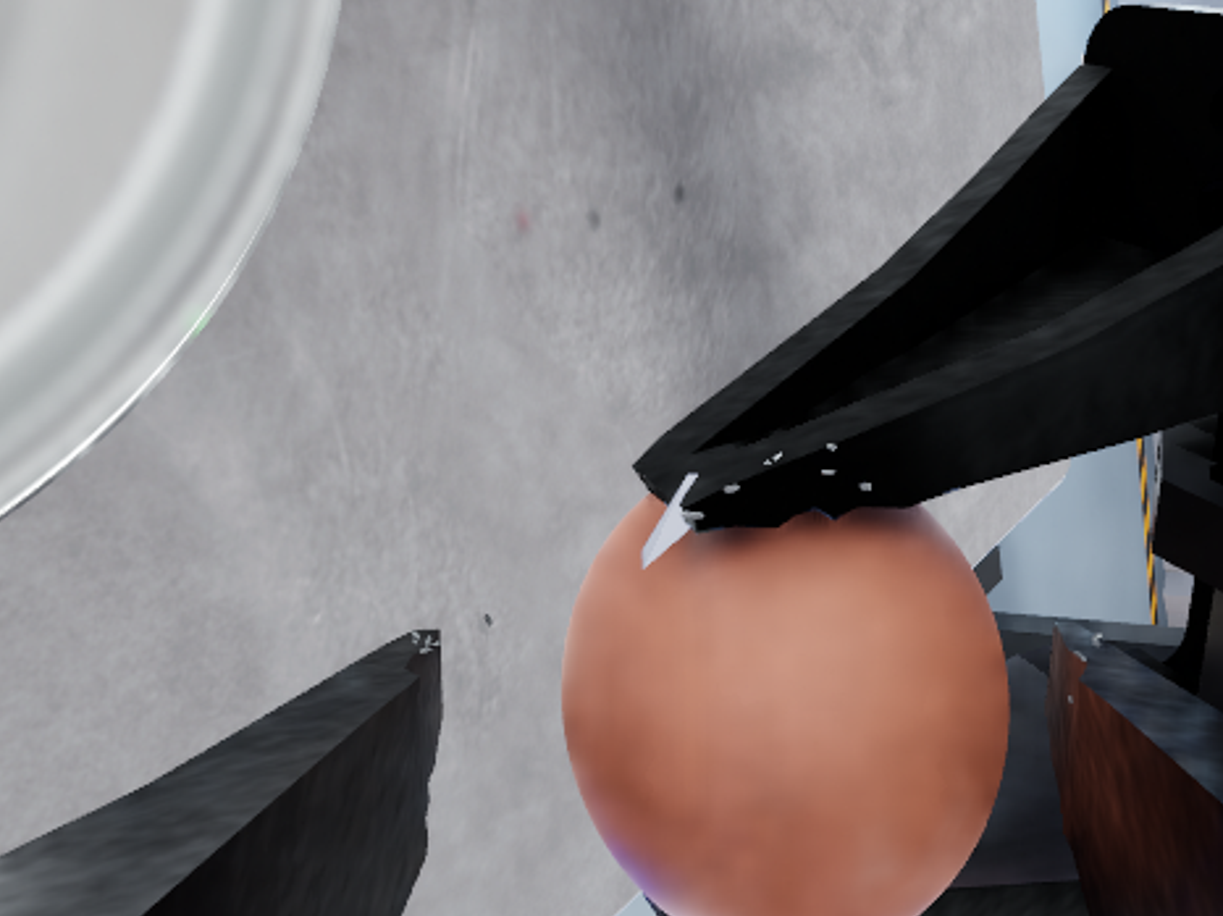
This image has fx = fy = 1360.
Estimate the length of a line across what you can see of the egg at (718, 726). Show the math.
Real size ~ 3.8 cm
Opposite edges: (561, 720), (1007, 738)
Size in the image = sqrt((1007 - 561)**2 + (738 - 720)**2) = 446 px
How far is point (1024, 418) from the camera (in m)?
0.117
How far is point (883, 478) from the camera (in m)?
0.115
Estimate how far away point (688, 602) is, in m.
0.110
